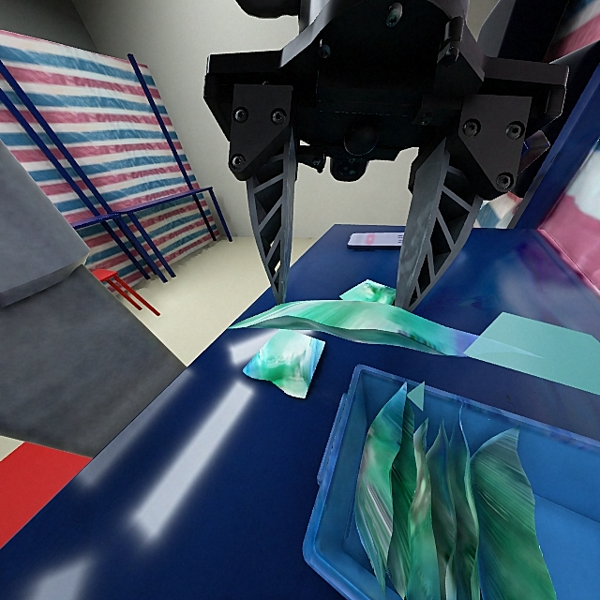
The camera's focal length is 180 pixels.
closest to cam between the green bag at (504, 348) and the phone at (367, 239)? The green bag
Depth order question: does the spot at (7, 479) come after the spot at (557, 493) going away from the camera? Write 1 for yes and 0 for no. 1
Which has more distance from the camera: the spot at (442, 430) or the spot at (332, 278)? The spot at (332, 278)
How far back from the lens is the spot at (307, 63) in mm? 69 mm
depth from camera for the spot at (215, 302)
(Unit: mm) 1630 mm
